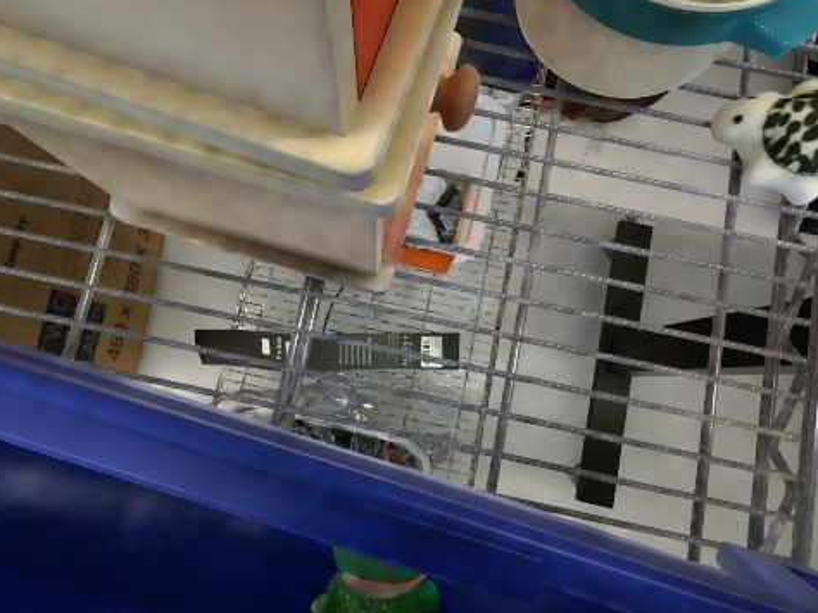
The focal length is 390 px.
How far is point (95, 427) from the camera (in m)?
0.063
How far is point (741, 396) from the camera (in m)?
0.900
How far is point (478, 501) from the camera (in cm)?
7.2
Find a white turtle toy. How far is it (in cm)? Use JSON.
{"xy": [782, 135], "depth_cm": 19.5}
